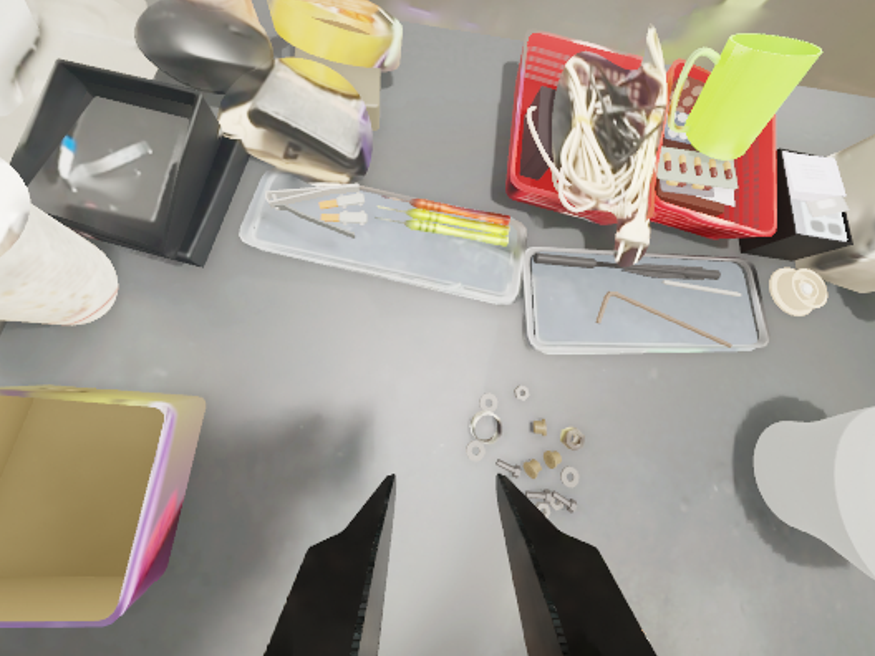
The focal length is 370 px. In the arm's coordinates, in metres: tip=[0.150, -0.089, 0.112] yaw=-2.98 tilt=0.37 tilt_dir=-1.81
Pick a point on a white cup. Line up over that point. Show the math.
White cup: at (77, 274)
Spot straight below the gripper: (399, 410)
Gap right in the image ≈ -0.219 m
Gap up in the image ≈ 0.093 m
Image right, in the arm's axes = (cos(yaw), sin(yaw)) = (cos(-2.98), sin(-2.98)) = (-0.987, -0.161)
Image up, in the arm's axes = (-sin(yaw), cos(yaw)) = (0.161, -0.987)
Move = gap right * image right + gap up * image up = -0.219 * (-0.987, -0.161) + 0.093 * (0.161, -0.987) = (0.231, -0.057) m
Target = tip + move = (0.150, -0.089) + (0.231, -0.057) = (0.381, -0.146) m
Distance to move = sqrt(0.231^2 + (-0.057)^2) = 0.238 m
Lined up before moving (within 0.02 m)? 0.238 >= 0.02, so no
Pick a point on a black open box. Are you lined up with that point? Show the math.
Black open box: at (140, 169)
Spot straight below the gripper: (399, 410)
Gap right in the image ≈ -0.215 m
Gap up in the image ≈ 0.188 m
Image right, in the arm's axes = (cos(yaw), sin(yaw)) = (cos(-2.98), sin(-2.98)) = (-0.987, -0.161)
Image up, in the arm's axes = (-sin(yaw), cos(yaw)) = (0.161, -0.987)
Move = gap right * image right + gap up * image up = -0.215 * (-0.987, -0.161) + 0.188 * (0.161, -0.987) = (0.242, -0.151) m
Target = tip + move = (0.150, -0.089) + (0.242, -0.151) = (0.392, -0.240) m
Distance to move = sqrt(0.242^2 + (-0.151)^2) = 0.285 m
Lined up (within 0.02 m)? 0.285 >= 0.02, so no
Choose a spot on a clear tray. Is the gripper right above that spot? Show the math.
Clear tray: at (398, 252)
Spot straight below the gripper: (399, 410)
Gap right in the image ≈ -0.005 m
Gap up in the image ≈ 0.138 m
Image right, in the arm's axes = (cos(yaw), sin(yaw)) = (cos(-2.98), sin(-2.98)) = (-0.987, -0.161)
Image up, in the arm's axes = (-sin(yaw), cos(yaw)) = (0.161, -0.987)
Move = gap right * image right + gap up * image up = -0.005 * (-0.987, -0.161) + 0.138 * (0.161, -0.987) = (0.027, -0.135) m
Target = tip + move = (0.150, -0.089) + (0.027, -0.135) = (0.177, -0.224) m
Distance to move = sqrt(0.027^2 + (-0.135)^2) = 0.138 m
Lined up (within 0.02 m)? 0.138 >= 0.02, so no
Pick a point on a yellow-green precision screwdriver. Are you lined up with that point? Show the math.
Yellow-green precision screwdriver: at (449, 221)
Spot straight below the gripper: (399, 410)
Gap right in the image ≈ 0.041 m
Gap up in the image ≈ 0.168 m
Image right, in the arm's axes = (cos(yaw), sin(yaw)) = (cos(-2.98), sin(-2.98)) = (-0.987, -0.161)
Image up, in the arm's axes = (-sin(yaw), cos(yaw)) = (0.161, -0.987)
Move = gap right * image right + gap up * image up = 0.041 * (-0.987, -0.161) + 0.168 * (0.161, -0.987) = (-0.013, -0.172) m
Target = tip + move = (0.150, -0.089) + (-0.013, -0.172) = (0.137, -0.261) m
Distance to move = sqrt((-0.013)^2 + (-0.172)^2) = 0.172 m
Lined up (within 0.02 m)? 0.172 >= 0.02, so no
